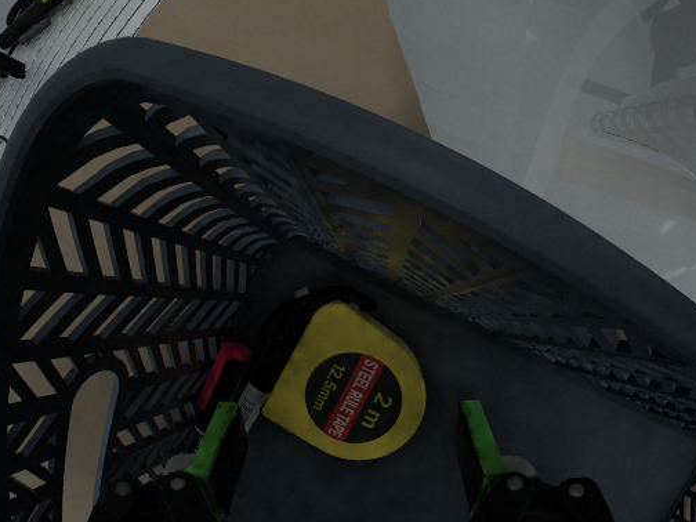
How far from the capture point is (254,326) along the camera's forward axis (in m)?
0.165

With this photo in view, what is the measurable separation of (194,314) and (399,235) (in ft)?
0.307

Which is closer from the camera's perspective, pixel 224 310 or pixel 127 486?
pixel 127 486

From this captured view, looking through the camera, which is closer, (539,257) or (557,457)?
(539,257)

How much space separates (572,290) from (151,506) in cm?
11.8

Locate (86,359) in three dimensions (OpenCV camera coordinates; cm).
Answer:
(-7.0, 2.5, 8.0)

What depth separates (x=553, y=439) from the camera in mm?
146

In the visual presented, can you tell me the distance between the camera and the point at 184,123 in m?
0.178

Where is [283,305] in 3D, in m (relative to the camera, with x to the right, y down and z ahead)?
(-0.025, 0.017, 0.146)

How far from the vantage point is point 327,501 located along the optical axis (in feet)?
0.515

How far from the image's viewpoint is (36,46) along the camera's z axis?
0.369m

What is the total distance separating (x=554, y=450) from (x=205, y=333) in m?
0.169

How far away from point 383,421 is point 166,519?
0.087 m

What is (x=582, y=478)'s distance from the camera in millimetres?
79

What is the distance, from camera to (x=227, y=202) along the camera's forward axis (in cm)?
10.4

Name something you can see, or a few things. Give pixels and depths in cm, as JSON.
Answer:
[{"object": "grey plastic basket", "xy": [414, 216], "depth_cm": 4.7}, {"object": "small yellow tape measure", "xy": [344, 397], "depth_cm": 13.8}]

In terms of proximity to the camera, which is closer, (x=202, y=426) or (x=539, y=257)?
(x=539, y=257)

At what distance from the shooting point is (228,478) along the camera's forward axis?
10.9cm
